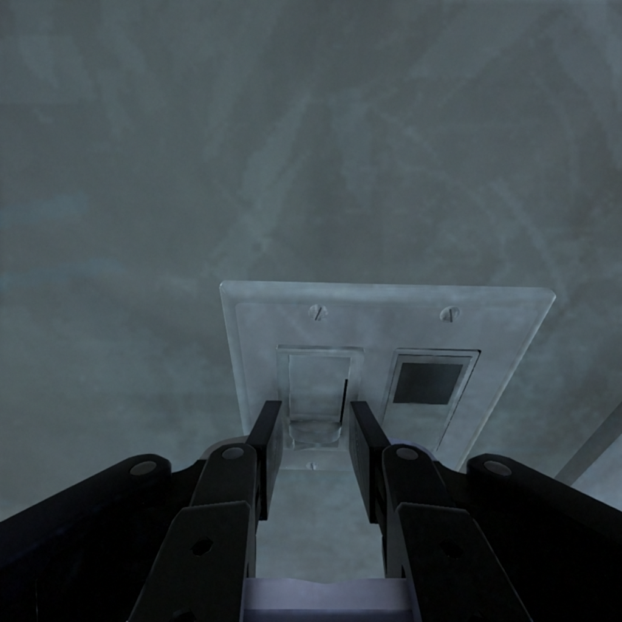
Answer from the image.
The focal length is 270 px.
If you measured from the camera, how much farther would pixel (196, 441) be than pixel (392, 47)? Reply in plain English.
The extra depth of pixel (196, 441) over pixel (392, 47) is 0.079 m.
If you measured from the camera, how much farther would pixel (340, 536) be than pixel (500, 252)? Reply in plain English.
The extra depth of pixel (340, 536) over pixel (500, 252) is 0.113 m.
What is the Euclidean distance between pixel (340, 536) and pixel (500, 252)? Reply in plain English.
The estimated distance from pixel (500, 252) to pixel (340, 536) is 0.223 m.
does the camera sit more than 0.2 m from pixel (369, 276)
No.
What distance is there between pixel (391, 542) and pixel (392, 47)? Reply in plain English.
Measured in 3D, the distance from pixel (391, 542) to pixel (392, 47) is 0.107 m.
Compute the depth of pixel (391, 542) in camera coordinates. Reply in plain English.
Looking through the camera, pixel (391, 542) is about 0.051 m away.
